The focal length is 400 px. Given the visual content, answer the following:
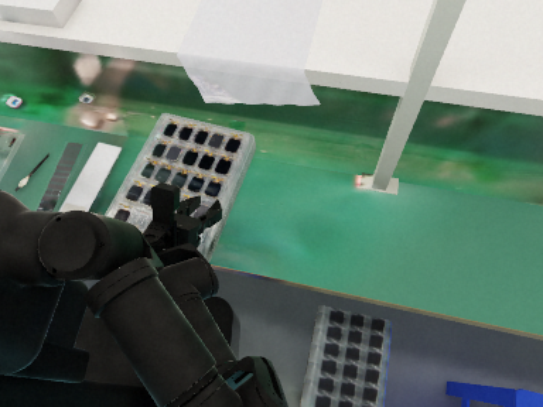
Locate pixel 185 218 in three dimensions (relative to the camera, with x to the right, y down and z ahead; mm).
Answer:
(-182, 31, 840)

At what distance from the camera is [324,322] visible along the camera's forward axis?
4.522 ft

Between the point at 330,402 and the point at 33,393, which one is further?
the point at 330,402

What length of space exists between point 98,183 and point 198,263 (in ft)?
1.932

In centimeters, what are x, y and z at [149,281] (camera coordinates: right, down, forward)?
(-15.5, 9.9, 50.4)

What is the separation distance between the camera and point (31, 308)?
1.849 feet

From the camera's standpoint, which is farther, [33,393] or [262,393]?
[33,393]

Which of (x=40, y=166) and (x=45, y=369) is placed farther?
(x=40, y=166)

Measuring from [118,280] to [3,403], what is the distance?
308 millimetres

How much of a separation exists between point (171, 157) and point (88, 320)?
691 millimetres

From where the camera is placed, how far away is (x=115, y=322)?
0.478 meters

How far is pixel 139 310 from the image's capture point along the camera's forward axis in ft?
1.569

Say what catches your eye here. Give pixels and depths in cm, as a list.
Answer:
- clear tray [229, 183]: 103.7 cm
- white sheet [94, 175]: 114.4 cm

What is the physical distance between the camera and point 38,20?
0.842 metres

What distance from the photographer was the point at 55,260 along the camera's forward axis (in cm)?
46.9

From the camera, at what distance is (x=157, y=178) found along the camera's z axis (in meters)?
1.060

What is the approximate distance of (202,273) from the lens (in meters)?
0.690

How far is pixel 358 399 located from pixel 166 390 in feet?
3.228
